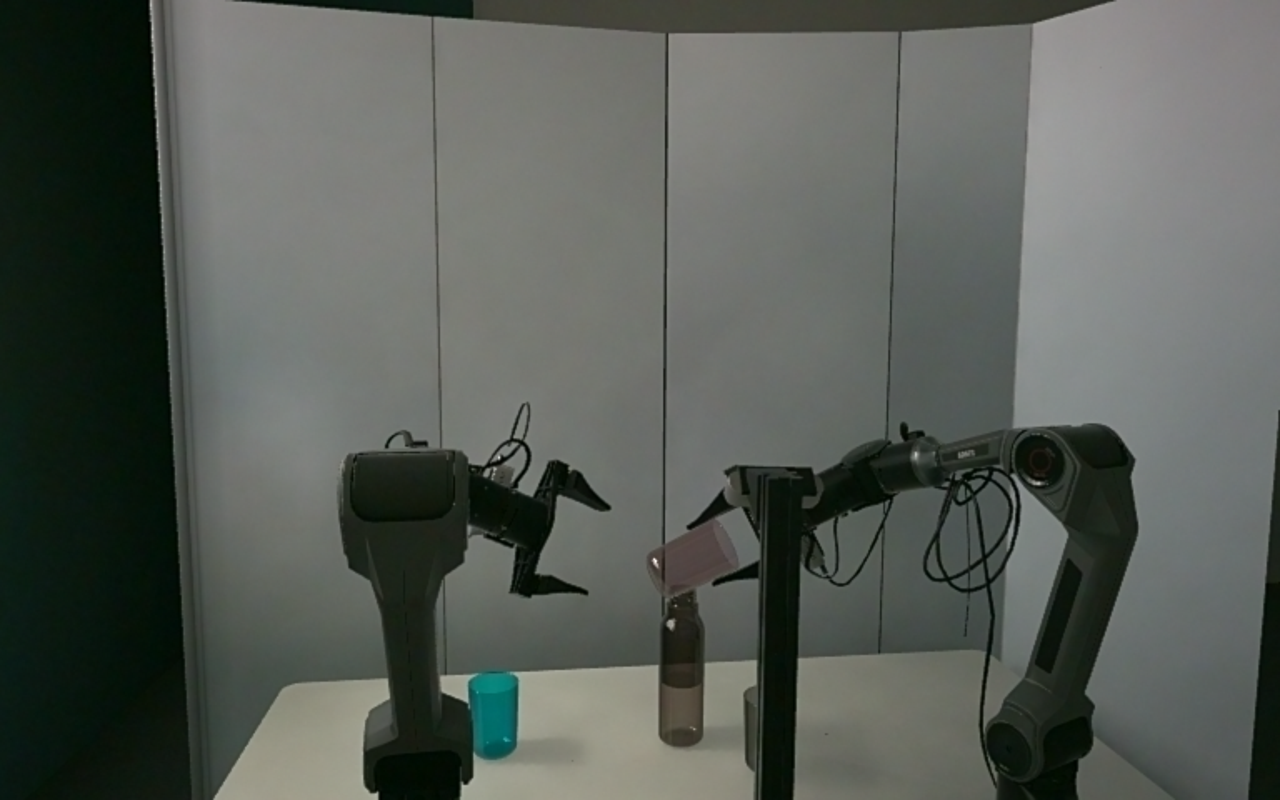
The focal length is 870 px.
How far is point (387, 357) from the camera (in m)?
1.504
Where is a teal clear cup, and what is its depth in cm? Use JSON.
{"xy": [490, 687], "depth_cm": 123.5}
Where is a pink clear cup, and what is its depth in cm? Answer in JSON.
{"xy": [675, 559], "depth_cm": 105.5}
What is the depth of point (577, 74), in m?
1.527
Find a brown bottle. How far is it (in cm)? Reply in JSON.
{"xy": [685, 645], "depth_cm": 120.2}
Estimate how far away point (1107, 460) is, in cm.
81.2
